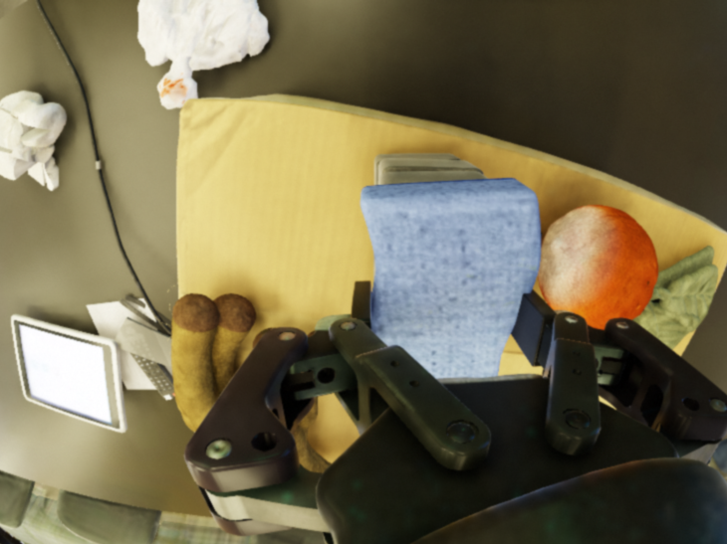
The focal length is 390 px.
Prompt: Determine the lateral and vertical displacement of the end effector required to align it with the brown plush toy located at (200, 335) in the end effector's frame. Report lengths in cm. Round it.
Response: Left 14 cm, down 5 cm.

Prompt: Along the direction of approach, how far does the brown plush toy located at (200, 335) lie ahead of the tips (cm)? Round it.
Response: 5 cm.

